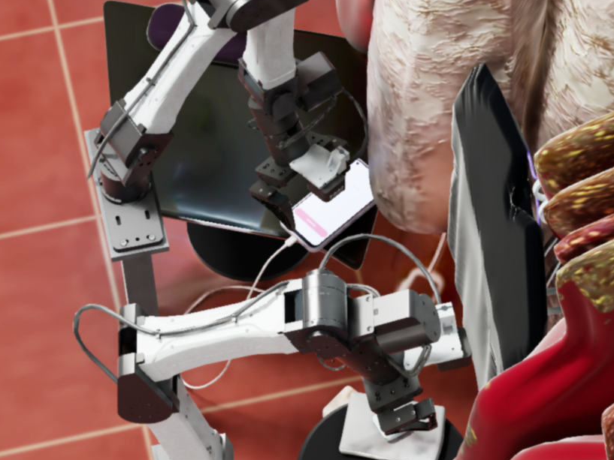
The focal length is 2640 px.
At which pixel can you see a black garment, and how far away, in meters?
[500,318], 3.436 meters

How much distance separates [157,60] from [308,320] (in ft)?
2.229

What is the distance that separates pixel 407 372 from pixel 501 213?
49.2cm

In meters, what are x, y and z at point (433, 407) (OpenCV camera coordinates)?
(0.145, 0.205, 3.033)

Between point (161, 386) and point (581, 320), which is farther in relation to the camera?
point (161, 386)

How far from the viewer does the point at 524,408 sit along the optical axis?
115.57 inches

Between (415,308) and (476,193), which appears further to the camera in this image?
(476,193)

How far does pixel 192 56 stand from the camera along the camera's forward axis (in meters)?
3.431

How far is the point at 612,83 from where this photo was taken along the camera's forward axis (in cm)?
340.0

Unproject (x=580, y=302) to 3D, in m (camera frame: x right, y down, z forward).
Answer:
(0.291, 0.077, 2.798)

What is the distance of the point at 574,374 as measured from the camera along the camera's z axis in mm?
2890

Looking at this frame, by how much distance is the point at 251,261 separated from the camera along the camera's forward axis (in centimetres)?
434.1

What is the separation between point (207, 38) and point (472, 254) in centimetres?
49.1

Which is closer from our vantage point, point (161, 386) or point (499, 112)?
point (161, 386)

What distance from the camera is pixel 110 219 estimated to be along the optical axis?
3593 millimetres

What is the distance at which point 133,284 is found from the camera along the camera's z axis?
12.517ft

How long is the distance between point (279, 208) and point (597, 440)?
94.4cm

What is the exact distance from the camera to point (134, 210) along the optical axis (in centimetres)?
359.9
